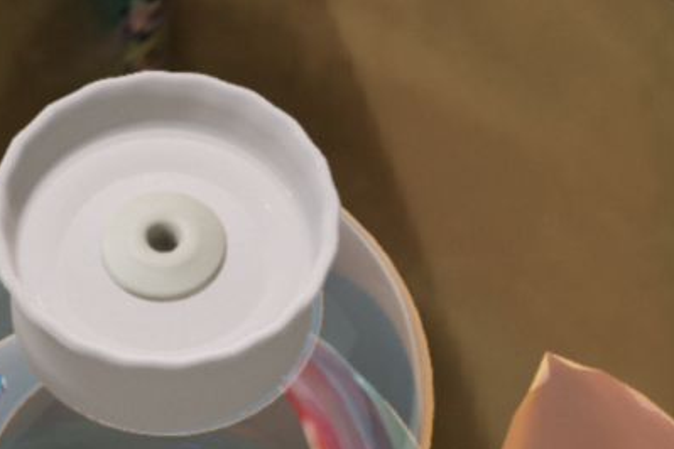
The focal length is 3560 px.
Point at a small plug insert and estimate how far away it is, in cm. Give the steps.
Position in the image: (171, 235)
Opposite edges: (99, 246), (227, 246)
Apparent size = 227 - 99 = 128 px
Physical size ≈ 1.7 cm
Distance from the camera = focal length × physical size / apparent size = 3560 × 1.7 / 128 = 47.3 cm
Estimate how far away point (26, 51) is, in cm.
55.6
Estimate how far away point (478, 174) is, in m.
0.547
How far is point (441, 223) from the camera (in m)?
0.564
